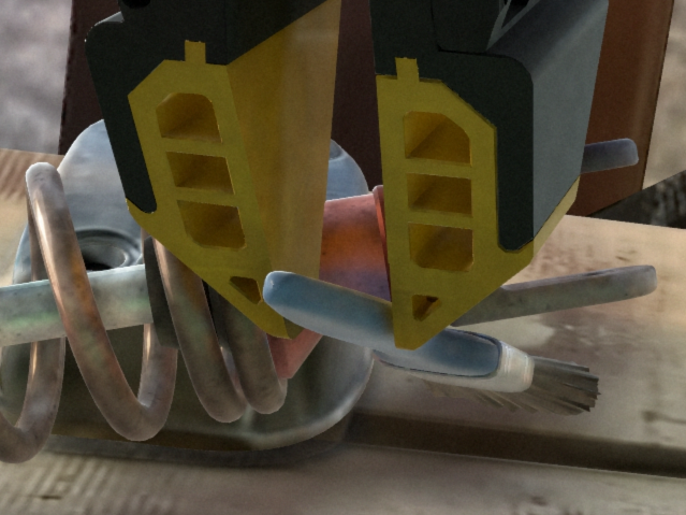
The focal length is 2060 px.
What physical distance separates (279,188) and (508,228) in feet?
0.147

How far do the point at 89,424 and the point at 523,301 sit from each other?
0.540 ft

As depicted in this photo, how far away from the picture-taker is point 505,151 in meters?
0.327

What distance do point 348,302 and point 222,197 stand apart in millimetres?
28

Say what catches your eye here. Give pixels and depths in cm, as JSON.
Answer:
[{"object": "grey shock absorber", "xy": [216, 334], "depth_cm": 39.5}, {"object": "blue handled paint brush", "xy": [331, 312], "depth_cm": 34.4}]

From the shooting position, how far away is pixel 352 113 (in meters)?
0.844

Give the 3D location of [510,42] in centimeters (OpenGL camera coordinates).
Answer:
(2.6, 3.4, -32.3)

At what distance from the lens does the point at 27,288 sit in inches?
16.29

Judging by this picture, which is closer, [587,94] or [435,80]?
[435,80]

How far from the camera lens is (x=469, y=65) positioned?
318 millimetres

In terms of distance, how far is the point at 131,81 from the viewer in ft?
1.119

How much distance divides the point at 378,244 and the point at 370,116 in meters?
0.442

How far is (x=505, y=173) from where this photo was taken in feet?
1.084

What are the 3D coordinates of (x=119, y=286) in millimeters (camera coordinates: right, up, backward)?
(-45, -6, -412)

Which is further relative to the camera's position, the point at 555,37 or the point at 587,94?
the point at 587,94

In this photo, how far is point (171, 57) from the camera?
33.5 centimetres

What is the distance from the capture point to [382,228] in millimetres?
405

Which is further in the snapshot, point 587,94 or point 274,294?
point 587,94
